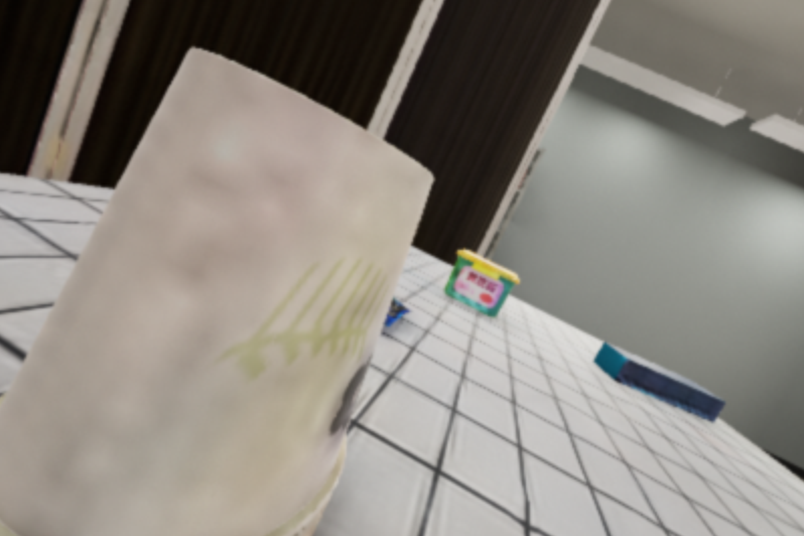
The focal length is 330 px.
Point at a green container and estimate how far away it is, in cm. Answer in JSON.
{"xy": [492, 299], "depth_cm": 41.8}
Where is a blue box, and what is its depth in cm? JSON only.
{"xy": [653, 389], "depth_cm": 41.0}
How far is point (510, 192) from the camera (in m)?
1.153
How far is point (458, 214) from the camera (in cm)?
109.9
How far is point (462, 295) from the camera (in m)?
0.425
